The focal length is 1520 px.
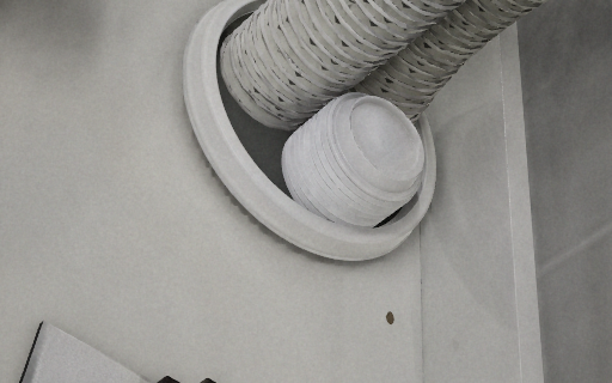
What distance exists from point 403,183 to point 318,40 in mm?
119

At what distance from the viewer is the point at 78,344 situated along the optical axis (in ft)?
3.108

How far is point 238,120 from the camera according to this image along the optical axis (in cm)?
111.3

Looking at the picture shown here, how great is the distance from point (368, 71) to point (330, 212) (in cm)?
10.5

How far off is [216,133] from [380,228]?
0.481ft

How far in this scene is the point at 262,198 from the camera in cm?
108.0

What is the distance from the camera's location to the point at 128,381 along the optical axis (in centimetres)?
95.7

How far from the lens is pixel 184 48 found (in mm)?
1128

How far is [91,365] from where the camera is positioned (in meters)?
0.946

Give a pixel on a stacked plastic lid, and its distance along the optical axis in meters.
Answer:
(294,181), 1.107 meters

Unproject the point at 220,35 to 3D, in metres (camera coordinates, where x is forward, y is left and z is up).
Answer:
(1.126, 0.063, 0.115)

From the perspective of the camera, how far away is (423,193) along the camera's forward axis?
118.4 centimetres

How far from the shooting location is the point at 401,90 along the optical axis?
3.771 feet

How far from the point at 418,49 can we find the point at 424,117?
0.123 metres

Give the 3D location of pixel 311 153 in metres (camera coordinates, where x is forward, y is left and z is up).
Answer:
(1.094, -0.004, 0.027)
